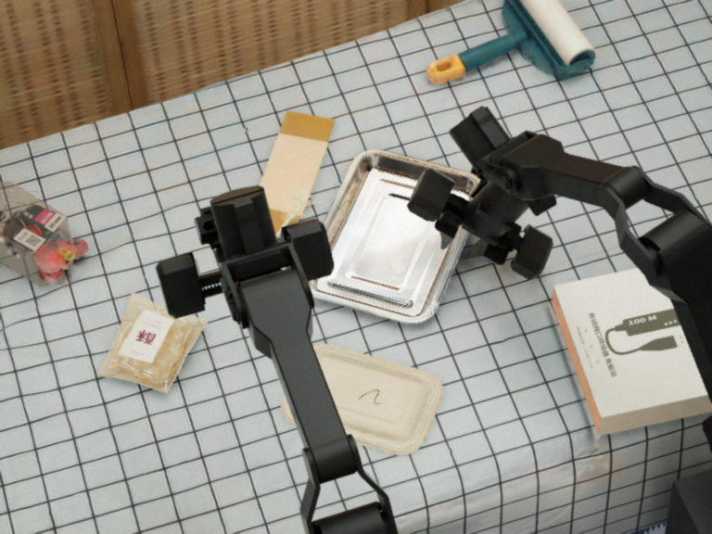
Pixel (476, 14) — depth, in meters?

It's roughly 2.9 m from the lens.

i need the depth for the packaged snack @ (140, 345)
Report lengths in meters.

2.5 m from the camera.

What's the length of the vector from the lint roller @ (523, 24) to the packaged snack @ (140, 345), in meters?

About 0.7 m, straight-line.

